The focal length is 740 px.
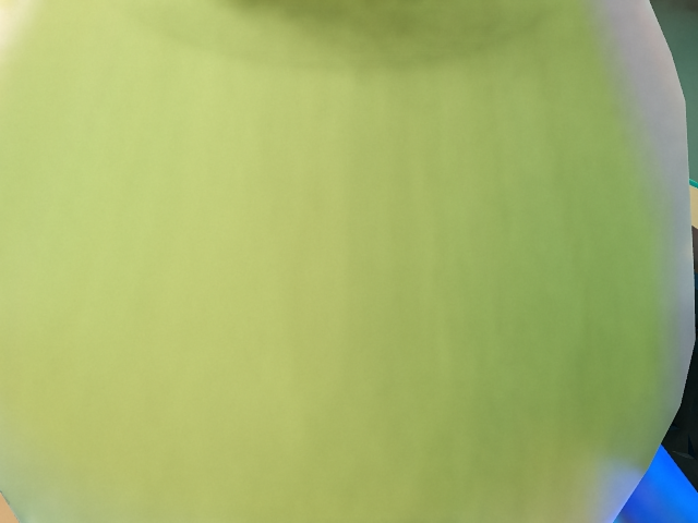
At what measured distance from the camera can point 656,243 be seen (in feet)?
0.14

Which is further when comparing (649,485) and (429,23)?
(649,485)

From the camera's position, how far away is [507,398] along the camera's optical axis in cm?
4.0

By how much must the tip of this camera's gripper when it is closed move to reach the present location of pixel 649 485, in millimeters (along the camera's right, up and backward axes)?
(61, -40, -45)

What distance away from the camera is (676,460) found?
2.92 inches

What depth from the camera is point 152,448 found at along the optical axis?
1.59 inches

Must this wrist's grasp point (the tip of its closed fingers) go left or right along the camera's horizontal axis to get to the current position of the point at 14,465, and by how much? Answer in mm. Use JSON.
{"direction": "left", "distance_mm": 18}

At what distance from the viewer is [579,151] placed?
1.44 inches

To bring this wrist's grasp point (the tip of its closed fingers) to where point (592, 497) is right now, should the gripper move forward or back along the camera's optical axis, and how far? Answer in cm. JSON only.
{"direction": "back", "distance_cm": 4.6}

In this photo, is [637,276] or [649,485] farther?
[649,485]

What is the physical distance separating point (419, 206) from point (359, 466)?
0.049 ft

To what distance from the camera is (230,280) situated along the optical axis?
35mm

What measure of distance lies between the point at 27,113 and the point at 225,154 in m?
0.01

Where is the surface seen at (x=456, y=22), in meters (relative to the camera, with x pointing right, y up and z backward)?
(0.004, 0.010, -0.031)

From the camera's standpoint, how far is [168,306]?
3.6 cm

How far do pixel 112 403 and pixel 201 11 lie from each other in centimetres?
2.1

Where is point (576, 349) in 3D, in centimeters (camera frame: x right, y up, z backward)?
(1.2, -0.5, -4.0)

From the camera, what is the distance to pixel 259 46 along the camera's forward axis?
3.1cm

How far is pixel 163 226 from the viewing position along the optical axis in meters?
0.04

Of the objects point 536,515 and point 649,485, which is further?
point 649,485

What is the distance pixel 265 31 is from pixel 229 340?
0.01 m

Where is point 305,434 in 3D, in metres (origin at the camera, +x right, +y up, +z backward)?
(-0.002, -0.009, -0.038)

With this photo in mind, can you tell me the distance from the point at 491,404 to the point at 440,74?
1.8 cm

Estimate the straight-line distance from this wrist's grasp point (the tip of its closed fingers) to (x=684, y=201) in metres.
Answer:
0.06
